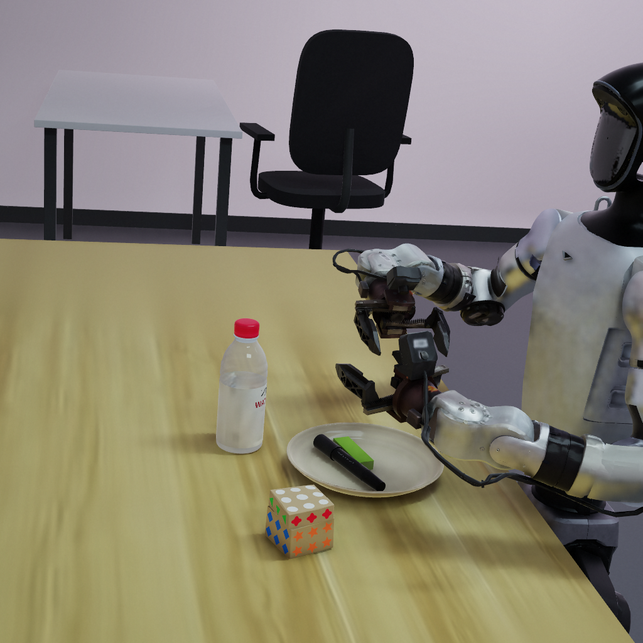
[request] What distance is the black marker pen at pixel x=346, y=461 from the camera at?
Options: 0.87m | 0.36m | 1.35m | 0.56m
[reply] 1.35m
[request] What's the depth of pixel x=449, y=307 in this frame?
Options: 3.14m | 1.56m | 2.21m | 4.46m
[reply] 1.56m
[request] Determine the distance from the black marker pen at pixel x=346, y=461 to the puzzle cube at pixel x=287, y=529.
Options: 0.21m | 0.12m | 0.65m | 0.37m
[reply] 0.21m
[request] For the bottle at pixel x=248, y=436 and the puzzle cube at pixel x=287, y=529, whose distance to the camera is larger?
Options: the bottle | the puzzle cube
[reply] the bottle
[request] Depth of pixel x=606, y=343 minus depth of pixel x=54, y=621?
Options: 0.14m | 0.23m
[reply] 0.23m
[request] Can you tell how far pixel x=503, y=633 is from the camera?
Options: 1.96m | 6.53m | 3.58m | 1.07m
[reply] 1.07m
[request] I want to know how far pixel x=627, y=122 is from the camera.
Options: 0.26m | 1.22m | 0.56m | 2.66m
[reply] 1.22m
[request] Can you measure the bottle at pixel x=248, y=436 to pixel x=260, y=447?
Options: 0.06m | 0.10m | 0.04m
[reply] 0.04m
